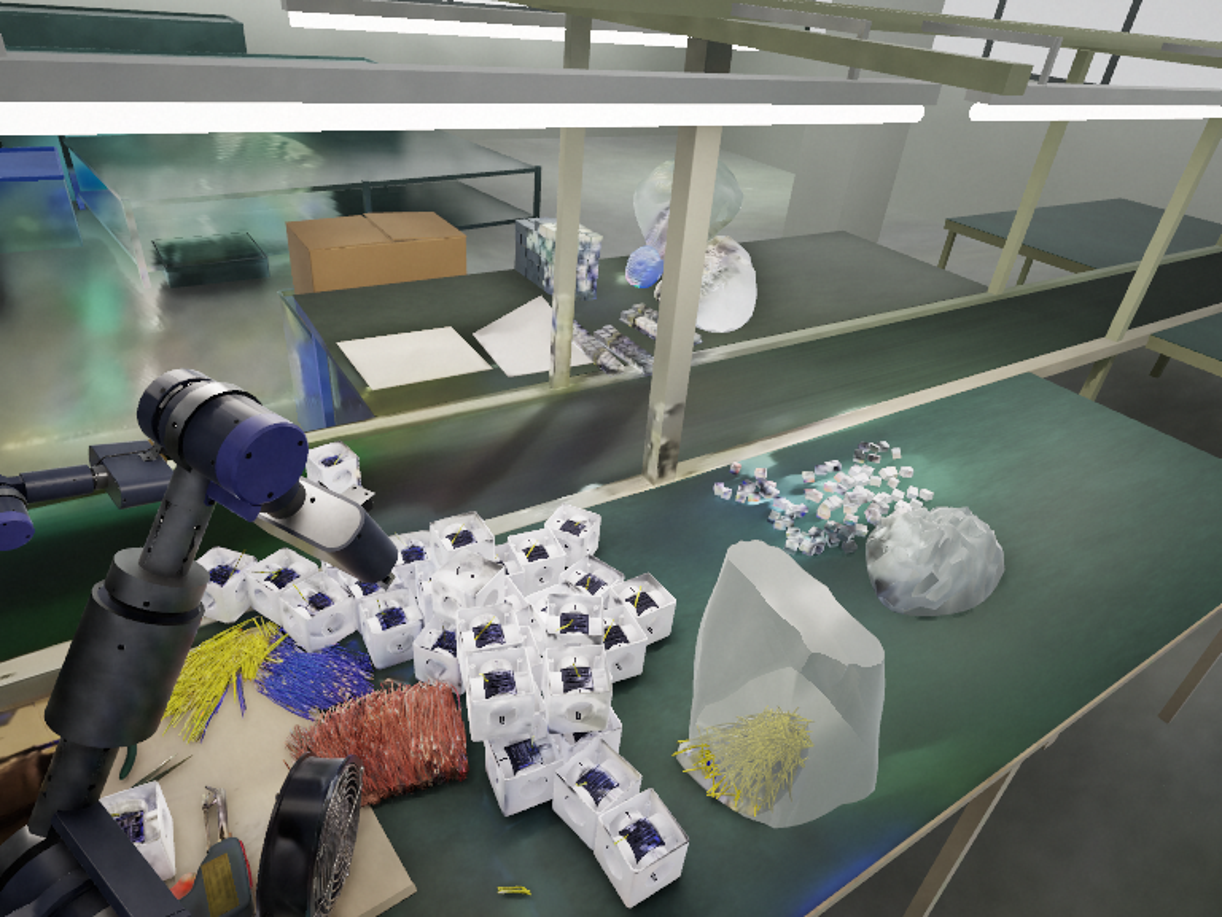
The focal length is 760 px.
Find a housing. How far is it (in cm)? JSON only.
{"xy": [500, 696], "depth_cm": 91.0}
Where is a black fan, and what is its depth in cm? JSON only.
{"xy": [317, 846], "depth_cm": 73.5}
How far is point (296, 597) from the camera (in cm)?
112.5
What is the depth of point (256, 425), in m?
0.483
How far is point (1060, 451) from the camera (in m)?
1.843
